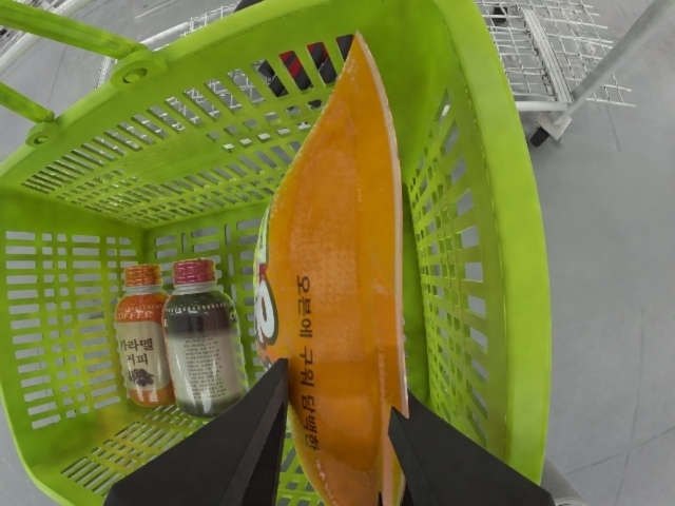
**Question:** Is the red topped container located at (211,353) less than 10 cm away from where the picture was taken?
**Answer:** no

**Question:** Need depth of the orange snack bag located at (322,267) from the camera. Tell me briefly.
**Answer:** Depth: 10 cm.

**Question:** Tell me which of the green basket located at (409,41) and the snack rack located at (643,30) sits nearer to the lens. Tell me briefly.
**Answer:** Pretty sure it's the green basket.

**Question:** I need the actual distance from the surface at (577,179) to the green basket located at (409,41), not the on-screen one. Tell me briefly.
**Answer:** It comes to 46 cm.

